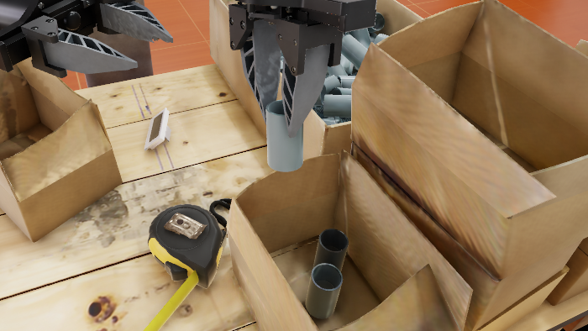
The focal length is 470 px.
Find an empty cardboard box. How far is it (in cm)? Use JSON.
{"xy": [529, 181], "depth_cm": 27.0}
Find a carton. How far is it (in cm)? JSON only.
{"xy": [498, 322], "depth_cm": 38.9}
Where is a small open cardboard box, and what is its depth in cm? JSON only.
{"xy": [36, 184], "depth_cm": 46.0}
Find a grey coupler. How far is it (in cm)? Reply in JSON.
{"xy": [278, 145], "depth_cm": 34.8}
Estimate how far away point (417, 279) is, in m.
0.351
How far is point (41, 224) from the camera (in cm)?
49.1
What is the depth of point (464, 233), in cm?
34.5
